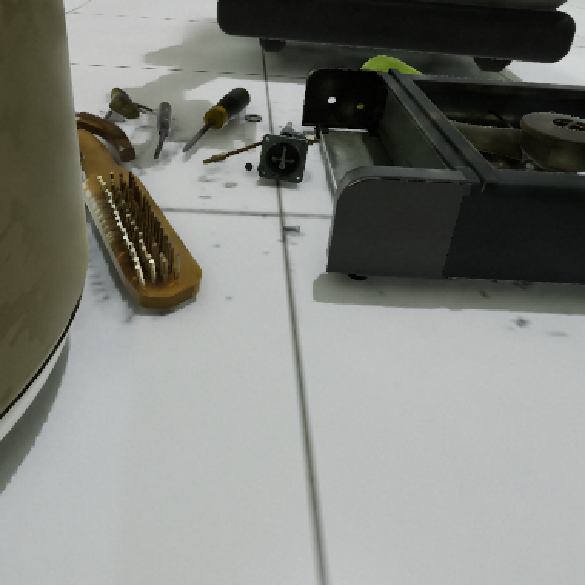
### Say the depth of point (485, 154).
44.4 cm.

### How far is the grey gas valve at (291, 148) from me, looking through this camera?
41.3 cm.

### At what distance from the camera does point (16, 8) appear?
13.0 cm.

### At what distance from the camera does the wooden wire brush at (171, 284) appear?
29.0 cm.

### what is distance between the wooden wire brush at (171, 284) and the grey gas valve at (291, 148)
18.3 cm.

